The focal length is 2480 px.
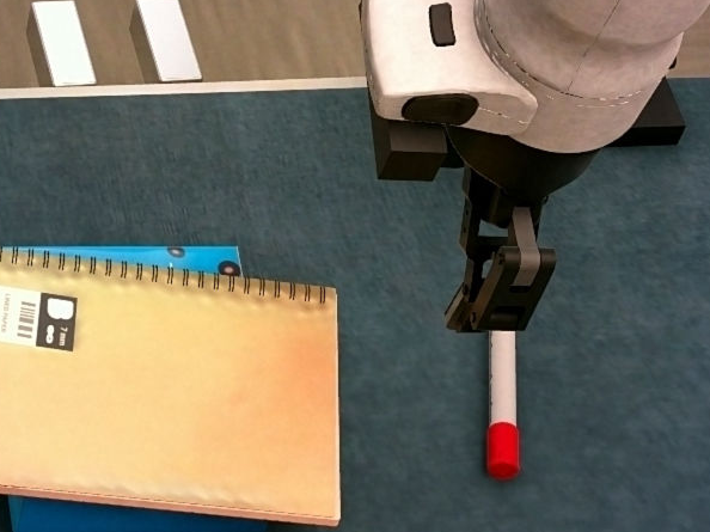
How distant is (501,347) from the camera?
144.4cm

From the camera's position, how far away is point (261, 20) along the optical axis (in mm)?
2669

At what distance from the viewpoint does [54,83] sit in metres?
1.570

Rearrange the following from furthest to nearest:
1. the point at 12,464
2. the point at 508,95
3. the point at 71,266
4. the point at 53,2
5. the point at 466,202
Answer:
1. the point at 53,2
2. the point at 71,266
3. the point at 12,464
4. the point at 466,202
5. the point at 508,95

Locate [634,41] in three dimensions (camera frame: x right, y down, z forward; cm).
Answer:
(11.3, -9.1, 100.3)

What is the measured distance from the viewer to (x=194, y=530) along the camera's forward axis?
132.1cm

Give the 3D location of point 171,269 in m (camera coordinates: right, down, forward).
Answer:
(-0.101, 0.002, 1.366)

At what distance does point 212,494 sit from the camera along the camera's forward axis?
50.23 inches

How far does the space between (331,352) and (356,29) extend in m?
1.374

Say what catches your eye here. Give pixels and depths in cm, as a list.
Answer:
- tan spiral notebook (67, 417): 128.7 cm

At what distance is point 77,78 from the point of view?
1577 mm

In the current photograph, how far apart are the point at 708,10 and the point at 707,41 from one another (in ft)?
0.171

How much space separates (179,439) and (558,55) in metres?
0.366

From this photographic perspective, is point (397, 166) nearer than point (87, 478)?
Yes

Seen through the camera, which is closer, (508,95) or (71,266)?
(508,95)

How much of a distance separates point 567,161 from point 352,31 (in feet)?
5.260

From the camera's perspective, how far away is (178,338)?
4.383 ft

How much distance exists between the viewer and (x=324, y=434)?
4.318ft
